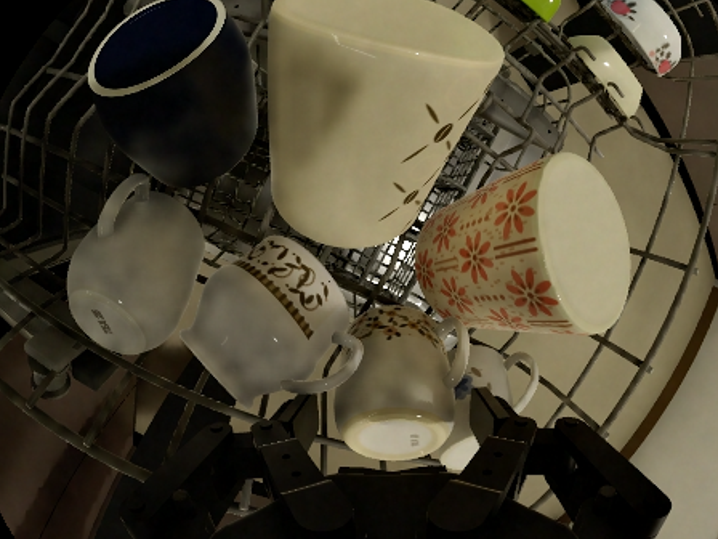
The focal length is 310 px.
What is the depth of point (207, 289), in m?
0.11
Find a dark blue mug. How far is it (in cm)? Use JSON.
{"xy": [207, 105], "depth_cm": 7.8}
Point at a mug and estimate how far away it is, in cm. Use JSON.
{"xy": [520, 228], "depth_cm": 9.9}
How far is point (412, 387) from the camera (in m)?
0.13
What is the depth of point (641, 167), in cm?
79.0
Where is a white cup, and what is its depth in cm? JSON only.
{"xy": [403, 408], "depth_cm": 12.3}
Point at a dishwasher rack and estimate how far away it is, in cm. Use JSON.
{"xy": [53, 312], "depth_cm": 9.2}
